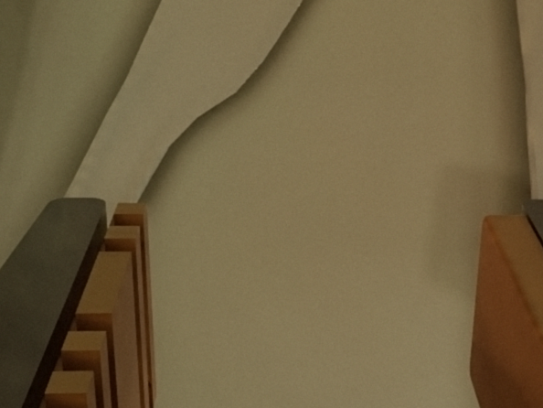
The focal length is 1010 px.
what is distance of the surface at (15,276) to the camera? 63 millimeters
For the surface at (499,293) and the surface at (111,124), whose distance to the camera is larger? the surface at (111,124)
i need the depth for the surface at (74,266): 64 millimeters
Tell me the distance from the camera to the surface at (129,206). 72 millimeters
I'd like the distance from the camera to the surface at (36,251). 66 millimeters
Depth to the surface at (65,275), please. 63 millimeters
